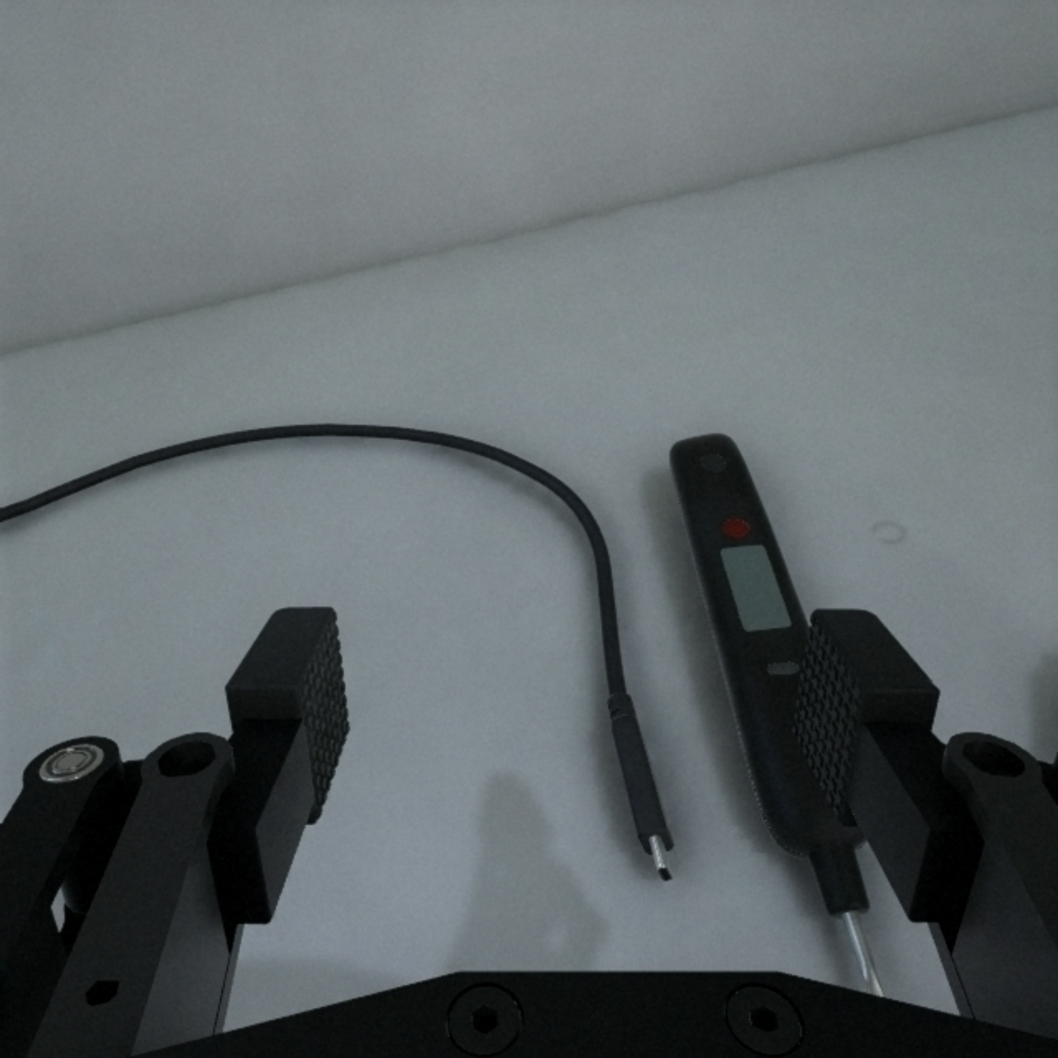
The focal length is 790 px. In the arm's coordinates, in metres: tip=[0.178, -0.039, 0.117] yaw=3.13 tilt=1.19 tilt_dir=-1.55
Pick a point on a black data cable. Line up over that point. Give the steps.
Black data cable: pixel (648, 815)
Going straight down, the gripper lands at: (591, 944)
Error right in the picture ~ 0.014 m
Error up in the picture ~ 0.021 m
Picture right, in the arm's axes = (cos(yaw), sin(yaw)) = (cos(3.13), sin(3.13)) = (-1.000, 0.012)
Picture up, in the arm's axes = (-sin(yaw), cos(yaw)) = (-0.012, -1.000)
Move = error right * picture right + error up * picture up = 0.014 * (-1.000, 0.012) + 0.021 * (-0.012, -1.000) = (-0.014, -0.021) m
Goal = tip + move = (0.178, -0.039) + (-0.014, -0.021) = (0.164, -0.060) m
Distance to move = sqrt((-0.014)**2 + (-0.021)**2) = 0.025 m
Lined up to begin with (within 0.02 m)? 0.025 >= 0.02, so no
